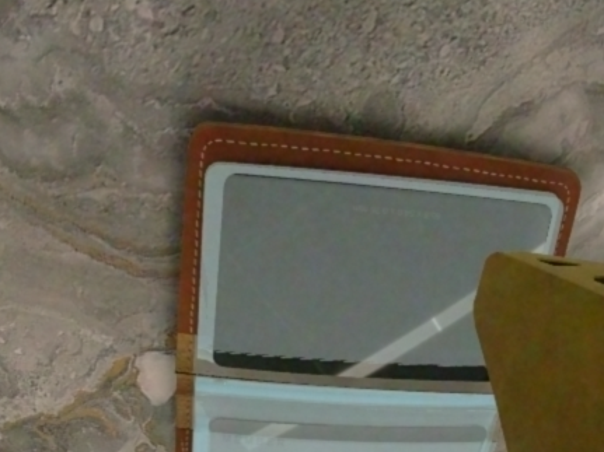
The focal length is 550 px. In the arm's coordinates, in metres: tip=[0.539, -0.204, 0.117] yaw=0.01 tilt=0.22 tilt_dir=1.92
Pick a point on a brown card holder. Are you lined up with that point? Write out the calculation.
Brown card holder: pixel (391, 447)
Where the gripper would land: (230, 207)
Error right in the picture ~ 0.048 m
Error up in the picture ~ -0.072 m
Picture right, in the arm's axes = (cos(yaw), sin(yaw)) = (cos(0.01), sin(0.01)) = (1.000, 0.010)
Picture up, in the arm's axes = (-sin(yaw), cos(yaw)) = (-0.010, 1.000)
Move = error right * picture right + error up * picture up = 0.048 * (1.000, 0.010) + (-0.072) * (-0.010, 1.000) = (0.049, -0.072) m
Goal = tip + move = (0.539, -0.204) + (0.049, -0.072) = (0.588, -0.276) m
Length of the move = sqrt(0.049**2 + (-0.072)**2) = 0.087 m
Lined up (within 0.02 m)? 0.087 >= 0.02, so no
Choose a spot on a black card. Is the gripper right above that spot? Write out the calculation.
Black card: pixel (439, 374)
Where the gripper would land: (230, 207)
Error right in the picture ~ 0.059 m
Error up in the picture ~ -0.048 m
Picture right, in the arm's axes = (cos(yaw), sin(yaw)) = (cos(0.01), sin(0.01)) = (1.000, 0.010)
Picture up, in the arm's axes = (-sin(yaw), cos(yaw)) = (-0.010, 1.000)
Move = error right * picture right + error up * picture up = 0.059 * (1.000, 0.010) + (-0.048) * (-0.010, 1.000) = (0.059, -0.047) m
Goal = tip + move = (0.539, -0.204) + (0.059, -0.047) = (0.598, -0.251) m
Length of the move = sqrt(0.059**2 + (-0.047)**2) = 0.075 m
Lined up (within 0.02 m)? 0.075 >= 0.02, so no
